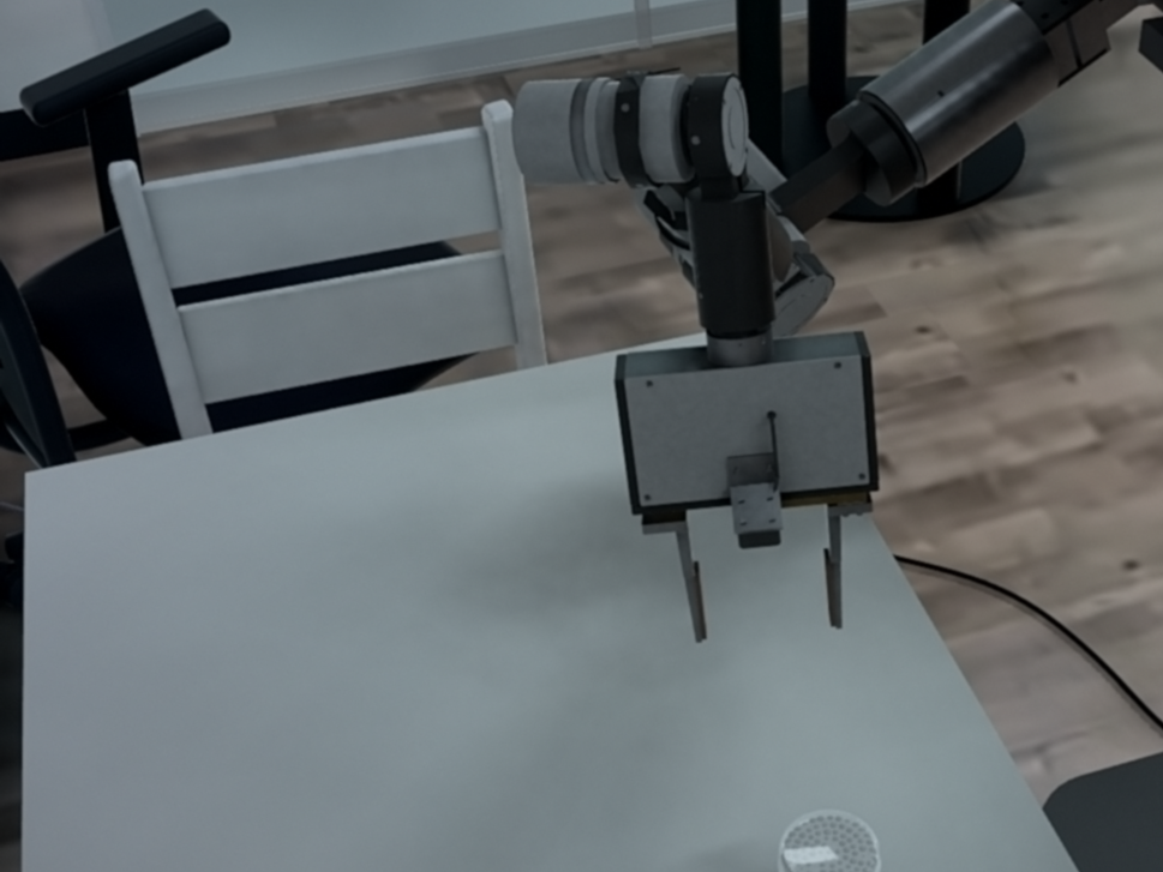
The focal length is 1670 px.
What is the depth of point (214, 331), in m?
1.579
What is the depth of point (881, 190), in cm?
123.9
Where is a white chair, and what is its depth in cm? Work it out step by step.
Pixel: (441, 317)
Edges: (144, 302), (530, 239)
Size in pixels = √((530 - 144)² + (302 - 239)²) = 391 px
Actual size ≈ 35.7 cm
Distance = focal length × actual size / size in pixels = 1670 × 35.7 / 391 = 152.5 cm
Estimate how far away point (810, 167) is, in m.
1.214
